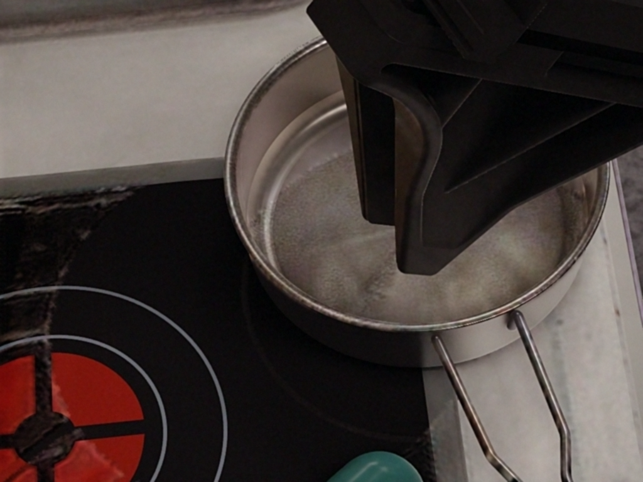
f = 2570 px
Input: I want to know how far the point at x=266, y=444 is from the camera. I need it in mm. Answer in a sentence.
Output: The distance between the lens and the point at x=266, y=444 is 643 millimeters.
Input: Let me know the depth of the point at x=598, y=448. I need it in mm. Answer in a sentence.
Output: From where the picture was taken, the point at x=598, y=448 is about 643 millimeters away.
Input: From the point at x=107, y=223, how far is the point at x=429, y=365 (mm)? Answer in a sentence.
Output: A string stretched from the point at x=107, y=223 to the point at x=429, y=365 would measure 98 millimeters.
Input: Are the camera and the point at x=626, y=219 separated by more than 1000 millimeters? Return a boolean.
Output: False
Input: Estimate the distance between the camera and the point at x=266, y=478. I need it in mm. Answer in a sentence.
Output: The point at x=266, y=478 is at a depth of 638 millimeters.
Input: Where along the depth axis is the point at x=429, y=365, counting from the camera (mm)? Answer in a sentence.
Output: Along the camera's viewing axis, the point at x=429, y=365 is 647 millimeters out.
